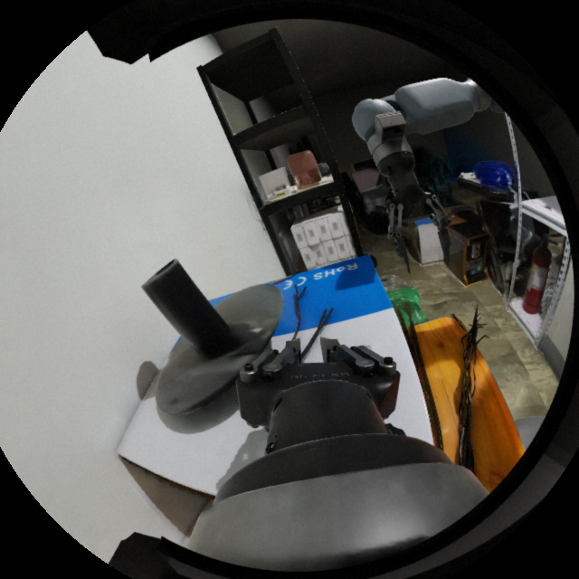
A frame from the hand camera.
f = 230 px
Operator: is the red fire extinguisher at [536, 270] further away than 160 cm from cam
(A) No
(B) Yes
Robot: (A) No
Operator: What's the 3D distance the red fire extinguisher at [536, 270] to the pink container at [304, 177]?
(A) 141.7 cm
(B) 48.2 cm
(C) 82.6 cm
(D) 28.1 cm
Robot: (A) 141.7 cm
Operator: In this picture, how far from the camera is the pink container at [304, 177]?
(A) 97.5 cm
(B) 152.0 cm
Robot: (A) 97.5 cm
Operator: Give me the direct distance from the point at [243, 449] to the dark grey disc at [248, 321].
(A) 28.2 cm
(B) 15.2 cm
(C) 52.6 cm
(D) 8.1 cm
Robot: (B) 15.2 cm
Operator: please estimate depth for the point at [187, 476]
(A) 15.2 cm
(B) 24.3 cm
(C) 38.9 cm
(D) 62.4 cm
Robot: (A) 15.2 cm
